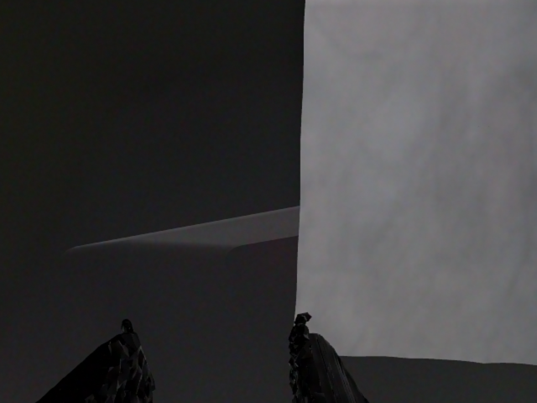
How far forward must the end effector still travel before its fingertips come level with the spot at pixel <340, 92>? 3.2 cm.
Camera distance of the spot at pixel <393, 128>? 10.7 cm.
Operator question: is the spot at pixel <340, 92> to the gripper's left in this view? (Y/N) N.
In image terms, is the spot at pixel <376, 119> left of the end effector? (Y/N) N.
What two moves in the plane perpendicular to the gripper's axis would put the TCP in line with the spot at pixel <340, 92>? 2.3 cm to the right, 3.8 cm up.
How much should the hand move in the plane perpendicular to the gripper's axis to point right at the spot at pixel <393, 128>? 3.4 cm to the right, 3.0 cm up.
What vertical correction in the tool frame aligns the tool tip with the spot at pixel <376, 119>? 3.2 cm up.
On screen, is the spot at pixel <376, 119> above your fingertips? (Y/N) Y.
